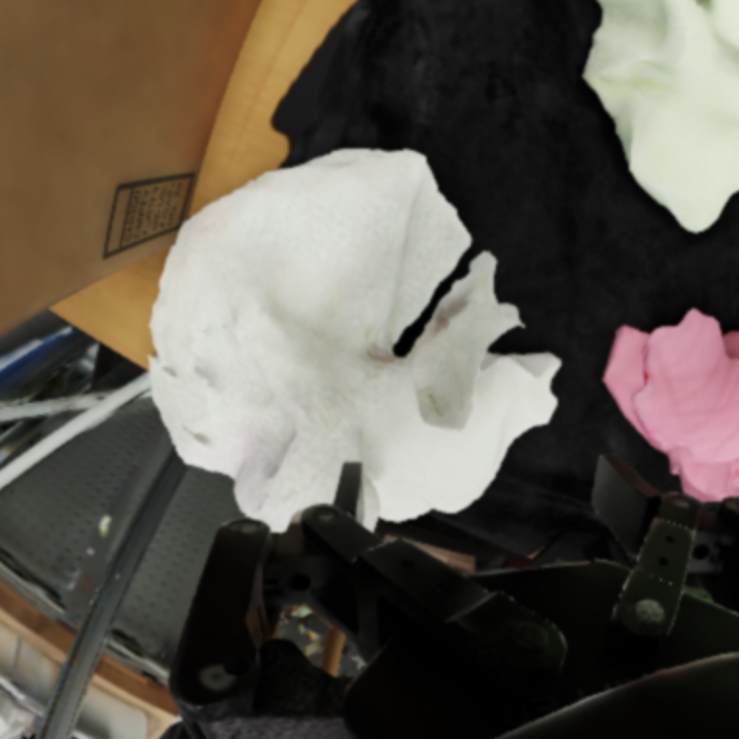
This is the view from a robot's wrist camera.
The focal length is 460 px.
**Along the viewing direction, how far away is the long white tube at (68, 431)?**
669 millimeters

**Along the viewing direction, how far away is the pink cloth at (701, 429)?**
257 millimeters

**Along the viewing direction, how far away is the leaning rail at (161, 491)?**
723 millimeters

